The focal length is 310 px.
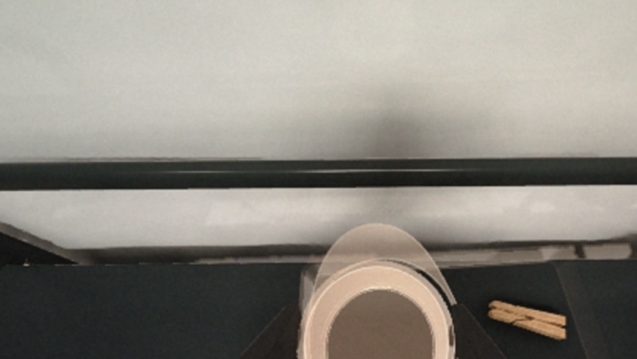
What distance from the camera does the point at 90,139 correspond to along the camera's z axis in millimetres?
152

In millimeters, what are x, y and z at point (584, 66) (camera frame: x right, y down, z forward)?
(87, -37, 88)

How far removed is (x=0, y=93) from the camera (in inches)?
5.37

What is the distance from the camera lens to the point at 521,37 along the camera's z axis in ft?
0.28

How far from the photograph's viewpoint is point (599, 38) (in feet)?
0.26

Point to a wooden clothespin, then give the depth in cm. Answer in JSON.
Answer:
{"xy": [510, 313], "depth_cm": 13.5}

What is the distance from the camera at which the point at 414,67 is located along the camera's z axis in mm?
99

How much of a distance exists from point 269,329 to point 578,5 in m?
0.12

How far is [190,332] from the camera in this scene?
0.18 metres

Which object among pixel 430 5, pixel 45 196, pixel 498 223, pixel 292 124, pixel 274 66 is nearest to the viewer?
pixel 430 5

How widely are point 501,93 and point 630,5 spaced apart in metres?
0.04

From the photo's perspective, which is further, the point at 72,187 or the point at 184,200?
the point at 184,200

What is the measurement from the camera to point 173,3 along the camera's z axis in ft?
0.32

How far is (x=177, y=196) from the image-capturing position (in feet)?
0.61

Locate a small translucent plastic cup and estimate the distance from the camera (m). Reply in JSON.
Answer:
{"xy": [402, 349], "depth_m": 0.079}

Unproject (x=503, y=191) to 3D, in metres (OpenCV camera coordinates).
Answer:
(0.101, 0.006, 0.149)

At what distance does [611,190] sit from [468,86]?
11.7 cm

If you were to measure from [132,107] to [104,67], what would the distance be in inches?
0.65

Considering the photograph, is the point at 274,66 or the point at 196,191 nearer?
the point at 274,66
